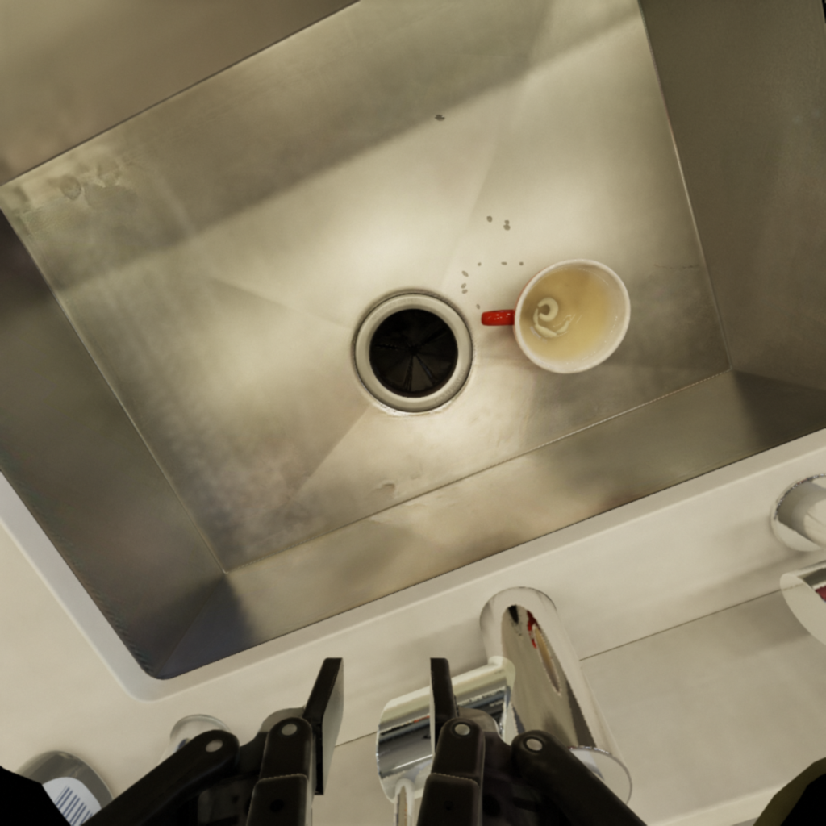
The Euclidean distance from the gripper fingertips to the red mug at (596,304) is 32.5cm.
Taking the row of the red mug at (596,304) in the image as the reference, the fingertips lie below it.
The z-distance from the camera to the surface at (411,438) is 45.3cm.
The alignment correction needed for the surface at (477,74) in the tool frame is 6.4cm to the right and 39.2cm up.
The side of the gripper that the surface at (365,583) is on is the left.
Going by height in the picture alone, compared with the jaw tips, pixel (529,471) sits higher.
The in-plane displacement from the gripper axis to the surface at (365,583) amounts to 2.8cm to the left and 2.7cm down.
